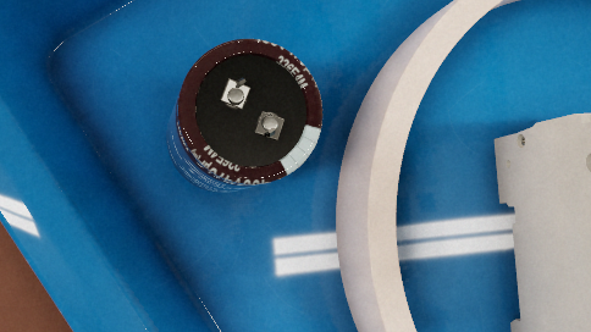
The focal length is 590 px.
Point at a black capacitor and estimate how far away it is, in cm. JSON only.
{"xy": [235, 120], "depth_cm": 12.6}
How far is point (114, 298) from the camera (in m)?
0.137
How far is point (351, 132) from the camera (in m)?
0.177
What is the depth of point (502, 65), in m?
0.187
